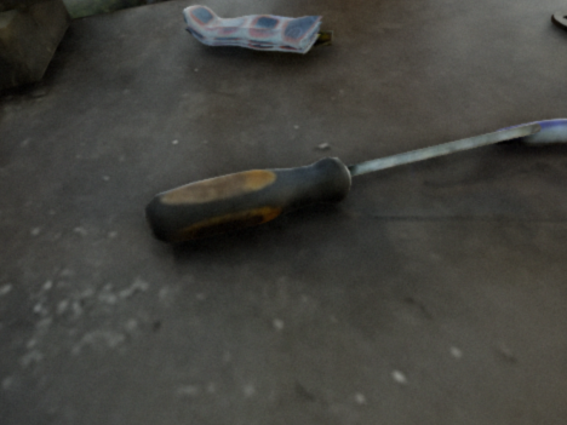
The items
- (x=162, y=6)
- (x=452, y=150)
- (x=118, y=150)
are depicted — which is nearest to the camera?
(x=452, y=150)

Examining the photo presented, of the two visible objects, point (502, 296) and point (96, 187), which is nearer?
point (502, 296)

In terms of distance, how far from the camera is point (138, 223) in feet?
0.468

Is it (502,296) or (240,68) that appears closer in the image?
(502,296)

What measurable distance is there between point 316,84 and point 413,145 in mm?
80

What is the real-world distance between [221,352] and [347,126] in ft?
0.451

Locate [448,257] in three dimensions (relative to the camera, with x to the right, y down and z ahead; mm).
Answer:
(64, 17, 133)

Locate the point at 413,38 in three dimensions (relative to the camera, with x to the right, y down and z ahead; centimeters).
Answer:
(9.7, -13.4, 24.7)

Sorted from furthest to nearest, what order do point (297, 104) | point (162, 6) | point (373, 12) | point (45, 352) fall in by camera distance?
1. point (162, 6)
2. point (373, 12)
3. point (297, 104)
4. point (45, 352)

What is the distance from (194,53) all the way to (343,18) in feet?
0.440

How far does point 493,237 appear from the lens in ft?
0.454

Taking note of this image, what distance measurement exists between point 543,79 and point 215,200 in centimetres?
21.7

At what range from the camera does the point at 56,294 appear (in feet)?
0.395

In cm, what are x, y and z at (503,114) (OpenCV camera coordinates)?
(12.0, -5.5, 18.7)

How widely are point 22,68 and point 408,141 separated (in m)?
0.278

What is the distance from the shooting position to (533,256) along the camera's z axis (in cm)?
13.3

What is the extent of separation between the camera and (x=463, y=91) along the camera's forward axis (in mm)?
202

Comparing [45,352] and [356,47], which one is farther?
[356,47]

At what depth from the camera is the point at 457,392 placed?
10.4 cm

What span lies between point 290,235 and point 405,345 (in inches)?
2.29

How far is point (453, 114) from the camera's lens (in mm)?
189

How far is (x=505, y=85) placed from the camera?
0.672 feet

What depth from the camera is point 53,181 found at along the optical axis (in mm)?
160
